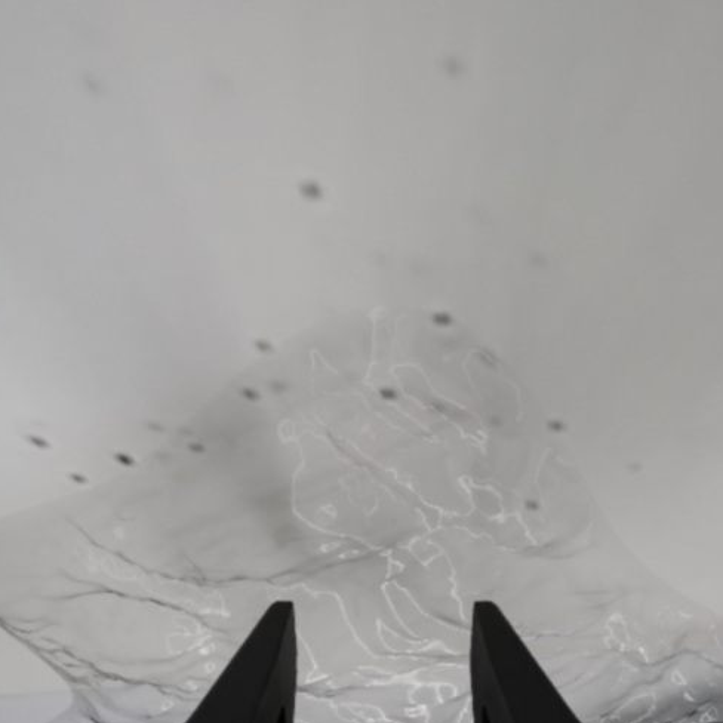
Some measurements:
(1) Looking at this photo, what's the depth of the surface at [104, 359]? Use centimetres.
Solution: 9.8 cm
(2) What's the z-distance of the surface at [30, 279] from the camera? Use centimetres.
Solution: 8.8 cm
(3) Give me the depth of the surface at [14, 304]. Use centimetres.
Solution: 9.1 cm
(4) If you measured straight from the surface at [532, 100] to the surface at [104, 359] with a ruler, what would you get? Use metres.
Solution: 0.059 m
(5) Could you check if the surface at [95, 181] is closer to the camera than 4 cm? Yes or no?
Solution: No
